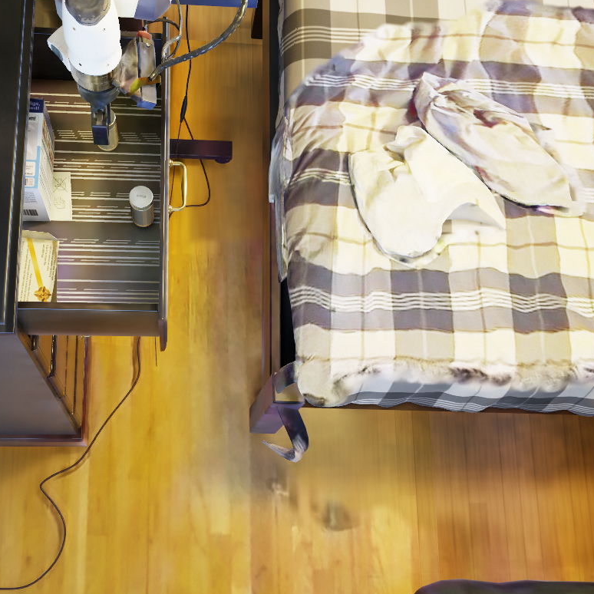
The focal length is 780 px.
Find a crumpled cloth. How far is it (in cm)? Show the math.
Location: (431, 177)
Opposite edges: (359, 209), (471, 171)
Size in pixels = √((471 - 359)² + (209 - 171)²) = 118 px
Actual size ≈ 31.7 cm
Depth = focal length × actual size / size in pixels = 780 × 31.7 / 118 = 209.5 cm
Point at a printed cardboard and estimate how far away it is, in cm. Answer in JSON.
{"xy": [59, 213], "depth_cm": 152.8}
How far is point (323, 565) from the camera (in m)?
2.398
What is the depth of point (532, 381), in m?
1.996
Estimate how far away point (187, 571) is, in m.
2.353
